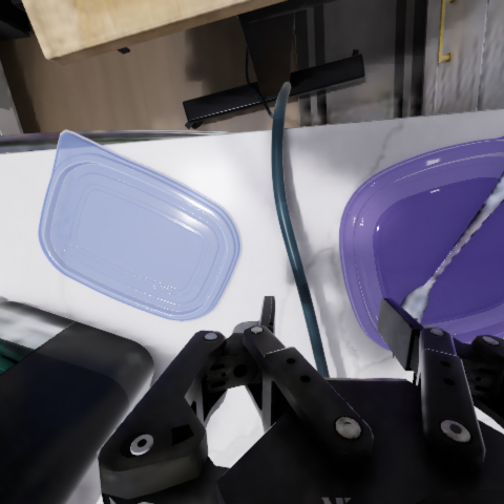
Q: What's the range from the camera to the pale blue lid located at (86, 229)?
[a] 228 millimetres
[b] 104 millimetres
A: a
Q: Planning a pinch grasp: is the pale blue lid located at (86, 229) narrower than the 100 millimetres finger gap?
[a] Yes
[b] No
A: b
